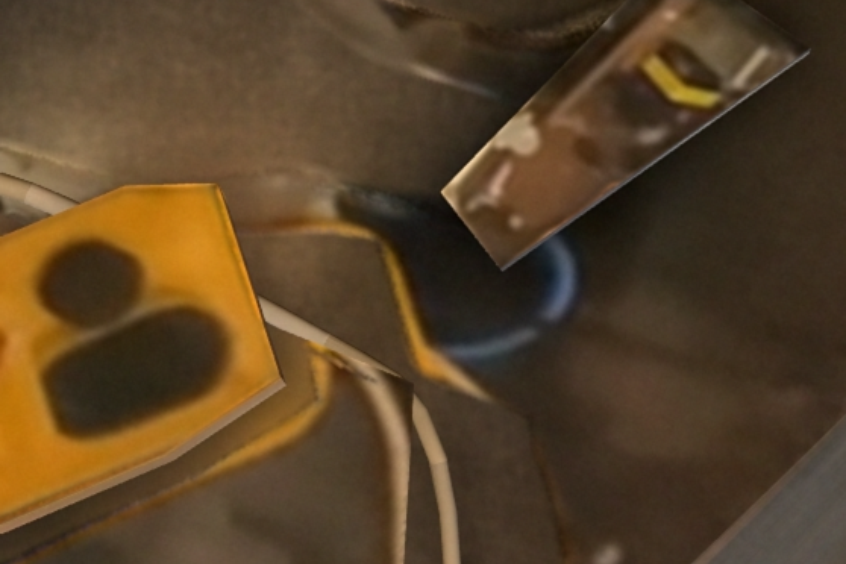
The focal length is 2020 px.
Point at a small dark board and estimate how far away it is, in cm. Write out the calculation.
Pixel: (683, 61)
Opposite edges: (453, 207), (743, 1)
Size in pixels = sqrt((743 - 453)^2 + (207 - 1)^2) = 356 px
Actual size ≈ 8.2 cm
Depth = focal length * actual size / size in pixels = 2020 * 8.2 / 356 = 46.5 cm
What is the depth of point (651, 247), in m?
0.462
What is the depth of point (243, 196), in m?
0.470
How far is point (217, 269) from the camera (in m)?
0.440
